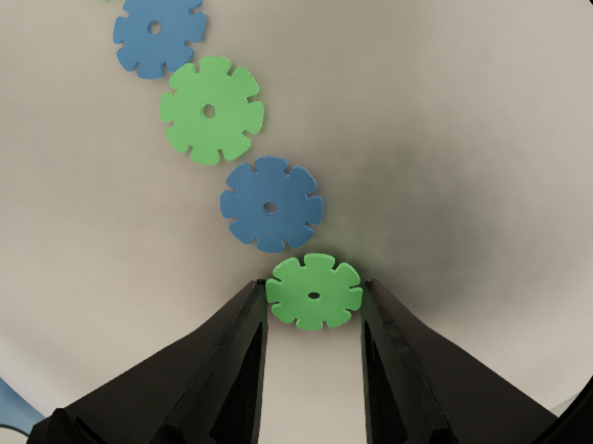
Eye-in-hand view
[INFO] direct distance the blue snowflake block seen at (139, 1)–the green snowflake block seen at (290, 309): 11.5 cm
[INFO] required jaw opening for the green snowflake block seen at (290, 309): 3.2 cm
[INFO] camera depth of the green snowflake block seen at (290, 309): 10.2 cm
